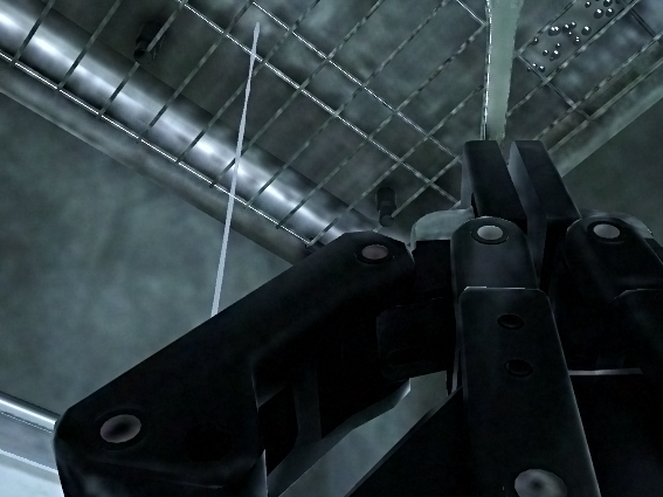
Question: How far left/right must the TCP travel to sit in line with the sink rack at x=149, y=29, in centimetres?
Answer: 15.3 cm to the left

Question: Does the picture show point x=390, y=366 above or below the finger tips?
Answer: below

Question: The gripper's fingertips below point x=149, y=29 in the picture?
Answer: yes

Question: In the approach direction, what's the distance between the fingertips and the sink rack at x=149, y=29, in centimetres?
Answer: about 31.9 cm

